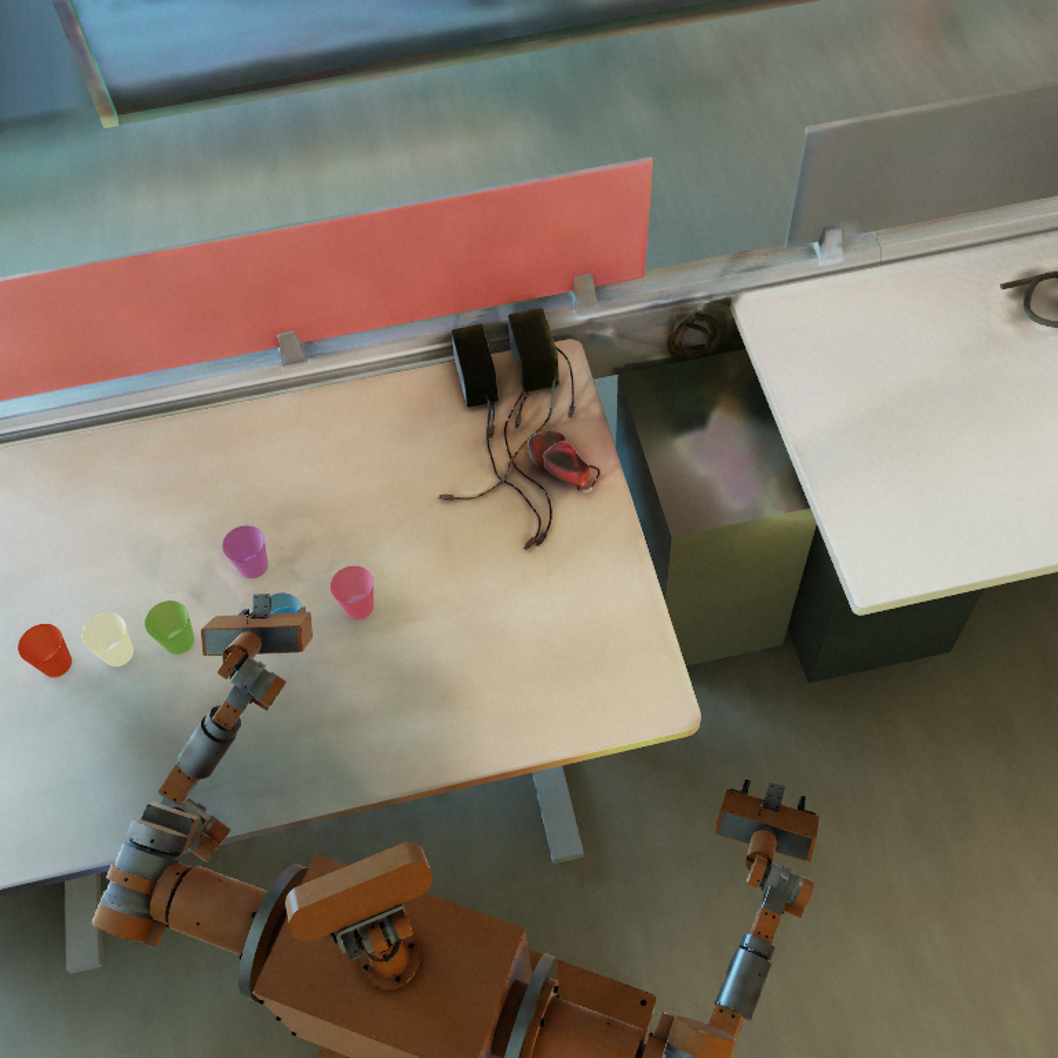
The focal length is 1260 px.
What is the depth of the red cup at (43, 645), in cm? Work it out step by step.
Real size ≈ 10.0 cm
Endpoints: (27, 630), (68, 670)
Size in the image = sqrt((68 - 27)^2 + (670 - 630)^2) = 57 px
Depth = focal length * real size / size in the image = 1260 * 10.0 / 57 = 221.1 cm
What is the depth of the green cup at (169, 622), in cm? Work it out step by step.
Real size ≈ 9.7 cm
Endpoints: (153, 606), (191, 645)
Size in the image = sqrt((191 - 153)^2 + (645 - 606)^2) = 54 px
Depth = focal length * real size / size in the image = 1260 * 9.7 / 54 = 226.3 cm
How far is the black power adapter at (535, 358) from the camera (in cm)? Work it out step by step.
Real size ≈ 15.8 cm
Endpoints: (523, 311), (544, 388)
Size in the image = sqrt((544 - 523)^2 + (388 - 311)^2) = 80 px
Depth = focal length * real size / size in the image = 1260 * 15.8 / 80 = 248.8 cm
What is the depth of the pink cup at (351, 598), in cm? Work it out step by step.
Real size ≈ 9.3 cm
Endpoints: (351, 566), (351, 618)
Size in the image = 618 - 566 = 52 px
Depth = focal length * real size / size in the image = 1260 * 9.3 / 52 = 225.3 cm
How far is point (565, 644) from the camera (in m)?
2.220
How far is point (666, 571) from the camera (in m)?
2.614
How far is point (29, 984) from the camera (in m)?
2.670
